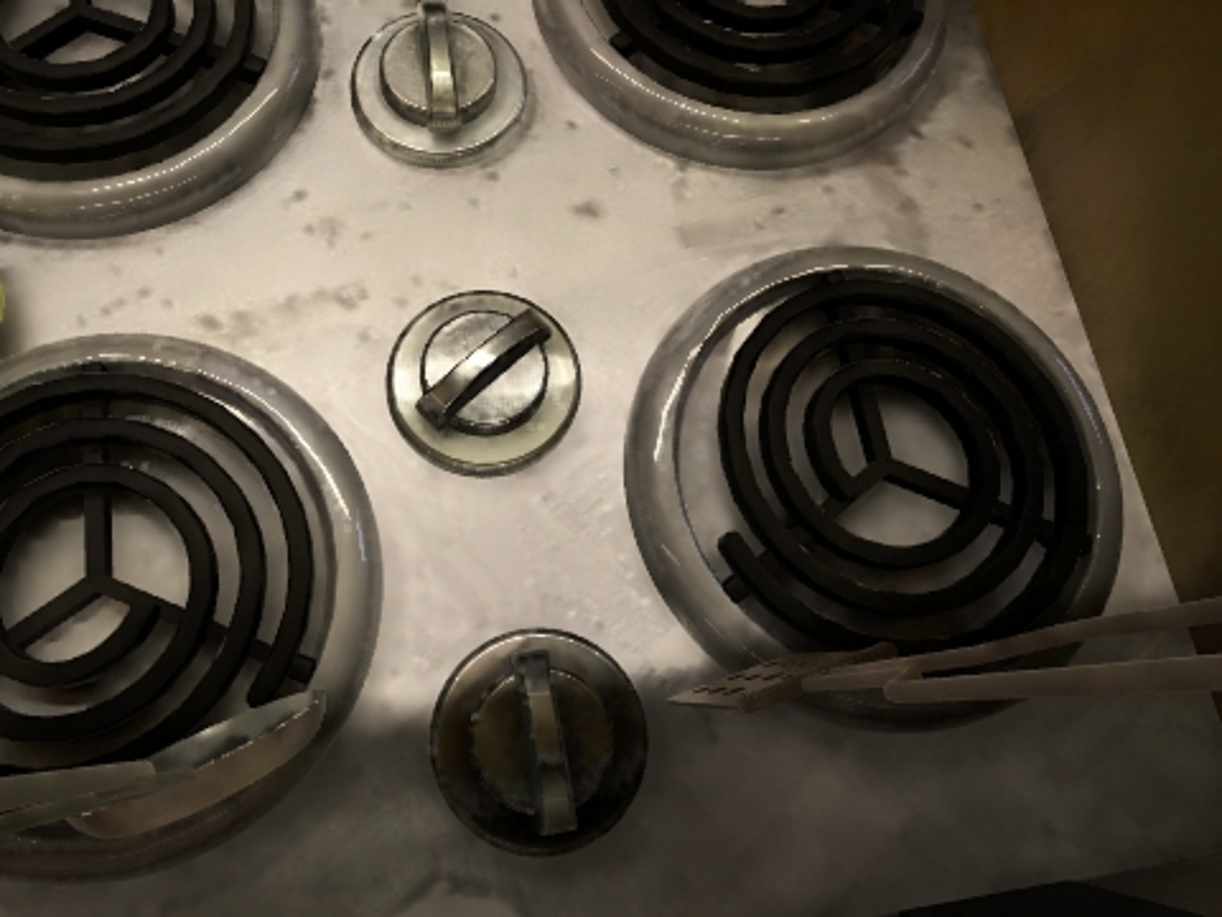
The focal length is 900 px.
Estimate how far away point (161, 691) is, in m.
0.205
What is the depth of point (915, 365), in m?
0.239
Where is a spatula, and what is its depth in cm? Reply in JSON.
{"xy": [1088, 678], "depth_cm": 6.0}
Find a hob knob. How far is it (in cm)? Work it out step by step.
Position in the image: (551, 767)
Endpoints: (484, 695), (600, 786)
Size in pixels = sqrt((600 - 484)^2 + (786 - 695)^2) = 147 px
Actual size: about 3.4 cm
Depth = focal length * actual size / size in pixels = 900 * 3.4 / 147 = 20.8 cm
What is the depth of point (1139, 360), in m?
0.247
